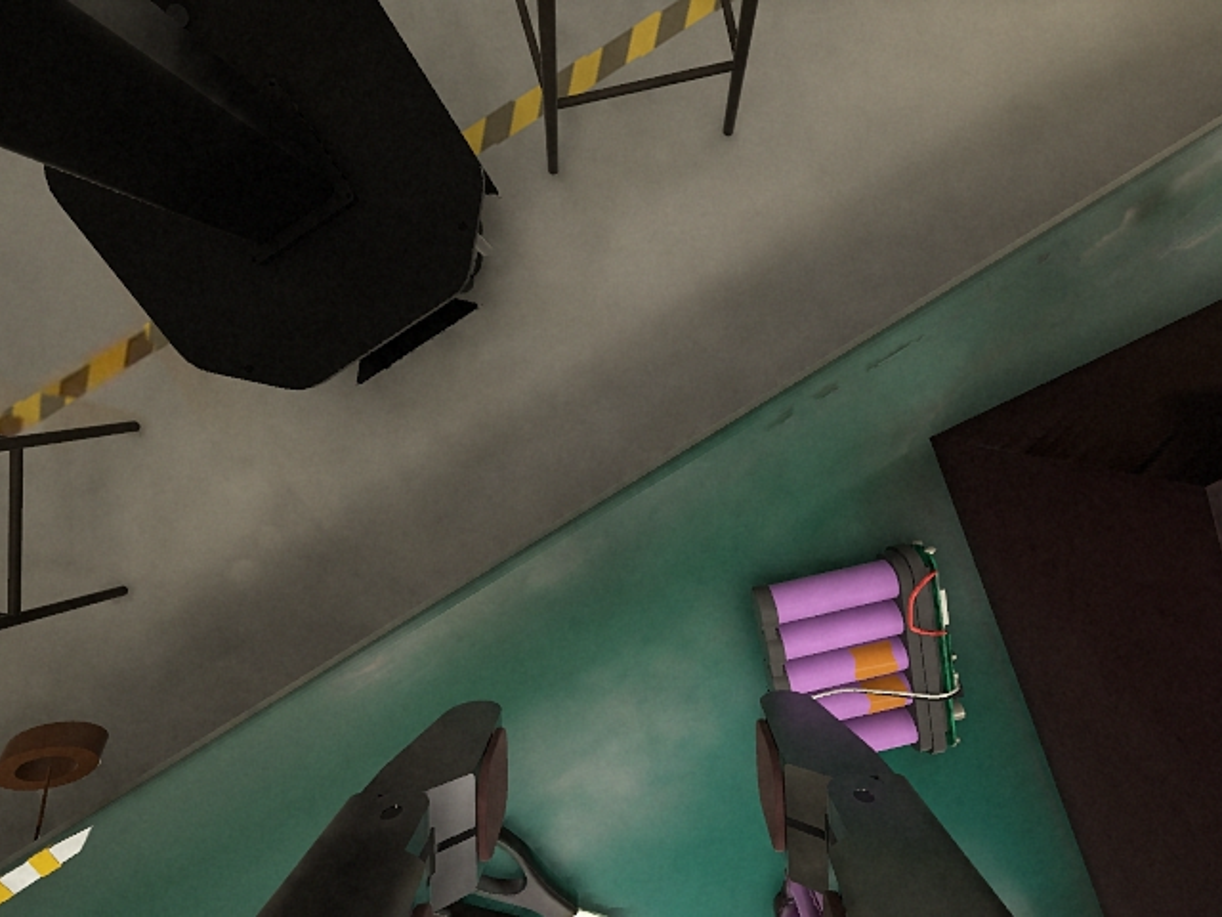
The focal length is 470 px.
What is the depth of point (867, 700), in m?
0.239
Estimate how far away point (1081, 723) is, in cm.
22.6
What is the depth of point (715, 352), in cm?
97.5
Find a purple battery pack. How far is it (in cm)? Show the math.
Location: (825, 654)
Endpoints: (765, 677), (950, 642)
Size in pixels = √((950 − 765)² + (677 − 642)²) = 188 px
Actual size ≈ 9.3 cm
Distance = focal length × actual size / size in pixels = 470 × 9.3 / 188 = 23.2 cm
